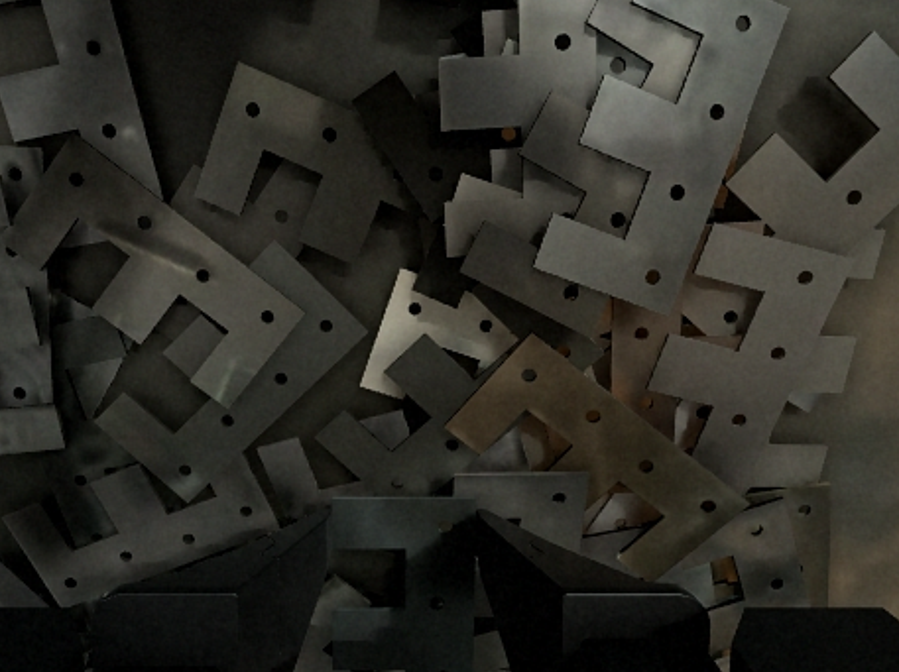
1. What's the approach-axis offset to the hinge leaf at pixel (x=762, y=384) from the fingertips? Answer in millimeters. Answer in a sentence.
Counting only the direction the gripper points, the hinge leaf at pixel (x=762, y=384) is ahead of the jaw tips by 8 mm.
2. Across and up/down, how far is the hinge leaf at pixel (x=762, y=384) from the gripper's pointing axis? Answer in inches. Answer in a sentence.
The alignment correction needed for the hinge leaf at pixel (x=762, y=384) in the tool frame is 5 in to the right and 2 in up.
